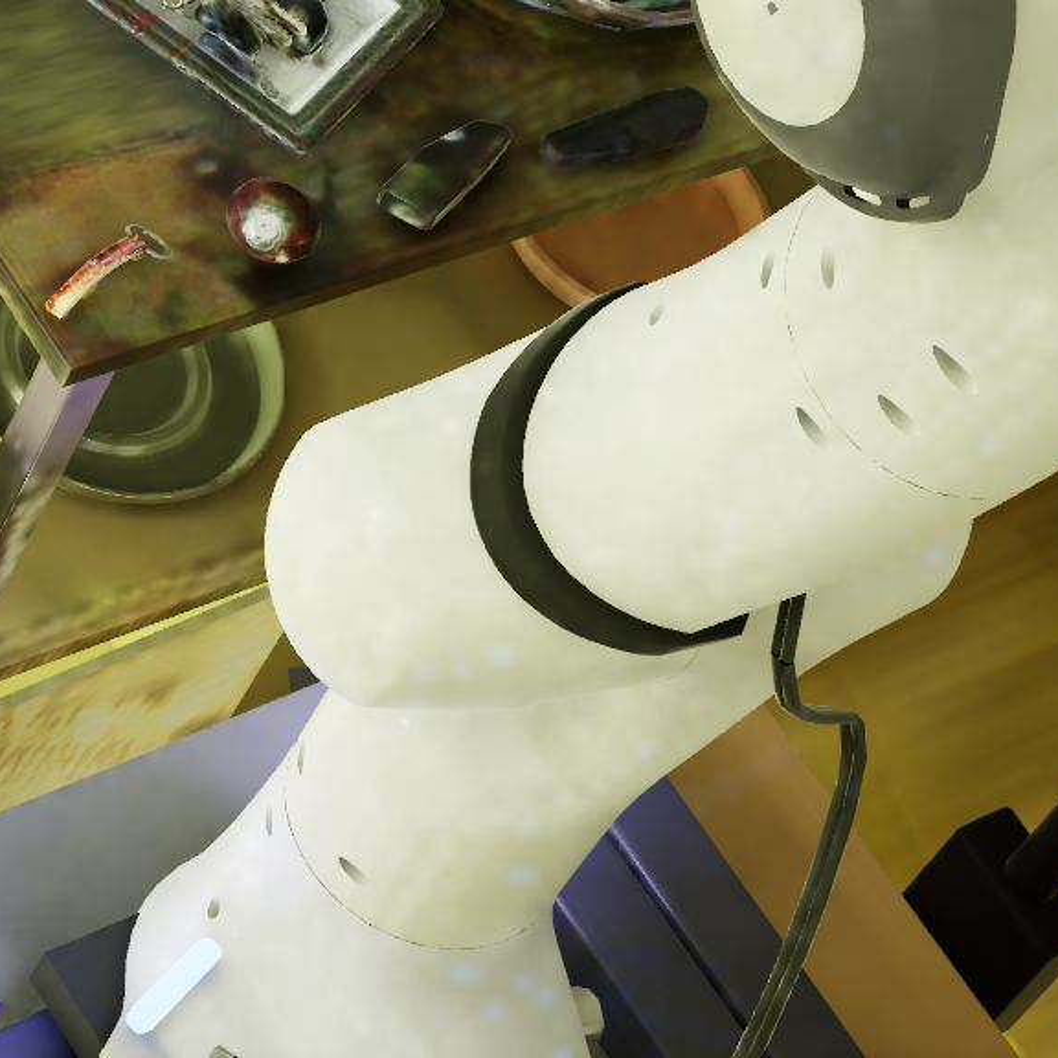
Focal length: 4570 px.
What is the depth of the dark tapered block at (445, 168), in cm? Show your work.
True size: about 3.1 cm
Endpoints: (424, 147), (468, 190)
Apparent size = sqrt((468 - 424)^2 + (190 - 147)^2) = 62 px
Depth = focal length * true size / apparent size = 4570 * 3.1 / 62 = 228.5 cm
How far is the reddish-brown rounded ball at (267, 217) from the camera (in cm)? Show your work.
True size: about 4.6 cm
Endpoints: (228, 204), (319, 235)
Apparent size = sqrt((319 - 228)^2 + (235 - 204)^2) = 96 px
Depth = focal length * true size / apparent size = 4570 * 4.6 / 96 = 219.0 cm
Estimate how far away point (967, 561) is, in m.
3.291
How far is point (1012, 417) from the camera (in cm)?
129.1
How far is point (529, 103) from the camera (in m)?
2.308
